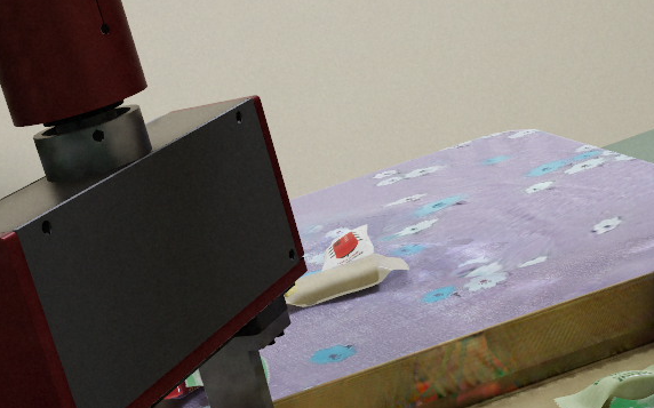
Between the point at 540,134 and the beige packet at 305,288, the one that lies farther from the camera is the point at 540,134.
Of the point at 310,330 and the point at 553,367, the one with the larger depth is the point at 310,330.
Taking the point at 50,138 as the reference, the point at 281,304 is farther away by 75 millimeters.
